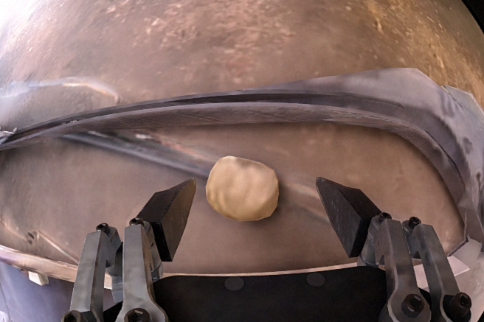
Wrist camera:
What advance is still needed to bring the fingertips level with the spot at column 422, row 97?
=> 2.4 centimetres
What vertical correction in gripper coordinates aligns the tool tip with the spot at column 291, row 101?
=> 4.8 centimetres up
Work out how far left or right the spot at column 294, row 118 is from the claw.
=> 3.0 centimetres to the right
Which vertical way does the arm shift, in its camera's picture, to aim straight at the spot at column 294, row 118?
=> Up
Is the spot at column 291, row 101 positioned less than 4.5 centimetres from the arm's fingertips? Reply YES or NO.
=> NO
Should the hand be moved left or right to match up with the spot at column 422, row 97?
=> Right
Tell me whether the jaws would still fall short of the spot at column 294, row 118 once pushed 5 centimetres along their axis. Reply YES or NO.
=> NO
